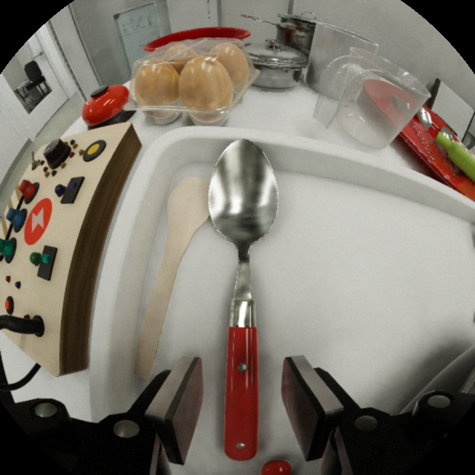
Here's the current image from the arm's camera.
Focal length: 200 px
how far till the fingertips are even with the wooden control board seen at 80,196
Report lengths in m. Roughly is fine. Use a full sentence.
Looking down the gripper's axis, the fingertips are behind the wooden control board seen at 80,196 by 0.03 m.
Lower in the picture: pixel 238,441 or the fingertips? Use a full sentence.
Pixel 238,441 is lower in the picture.
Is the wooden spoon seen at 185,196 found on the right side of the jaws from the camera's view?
No
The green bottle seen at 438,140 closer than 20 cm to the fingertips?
No
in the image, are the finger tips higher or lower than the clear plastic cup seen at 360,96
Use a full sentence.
In the image, the finger tips appear lower than the clear plastic cup seen at 360,96.
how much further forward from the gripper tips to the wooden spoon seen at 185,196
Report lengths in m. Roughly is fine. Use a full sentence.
The gripper's remaining advance to be level with the wooden spoon seen at 185,196 is 0.05 m.
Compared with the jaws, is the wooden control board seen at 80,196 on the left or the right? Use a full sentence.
For alignment with the wooden control board seen at 80,196, the direction of travel is left.
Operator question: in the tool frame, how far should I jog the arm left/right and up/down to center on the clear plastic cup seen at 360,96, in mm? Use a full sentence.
The alignment correction needed for the clear plastic cup seen at 360,96 in gripper coordinates is 99 mm to the right and 175 mm up.
